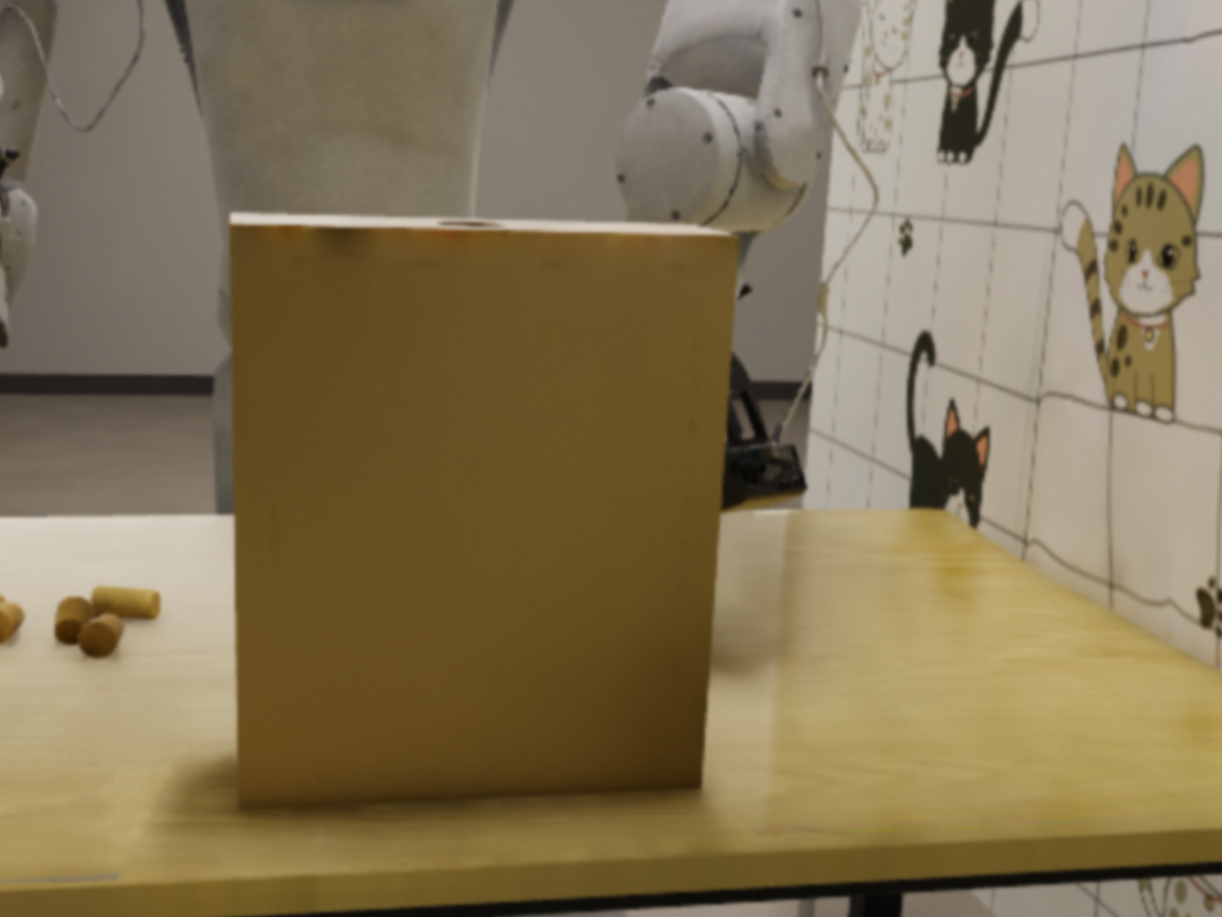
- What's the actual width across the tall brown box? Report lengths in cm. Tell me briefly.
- Roughly 22.2 cm.
